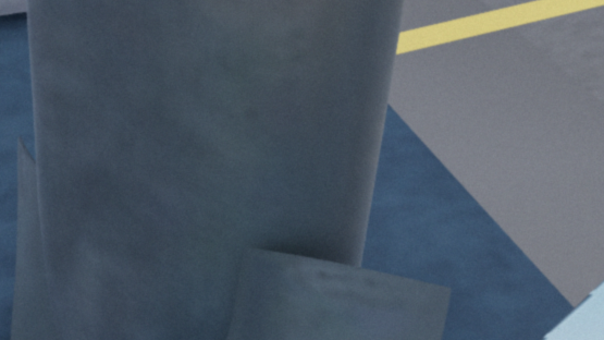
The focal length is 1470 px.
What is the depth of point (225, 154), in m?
0.266
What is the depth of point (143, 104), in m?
0.267
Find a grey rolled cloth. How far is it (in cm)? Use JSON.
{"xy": [188, 152], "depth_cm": 26.8}
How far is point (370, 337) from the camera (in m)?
0.280
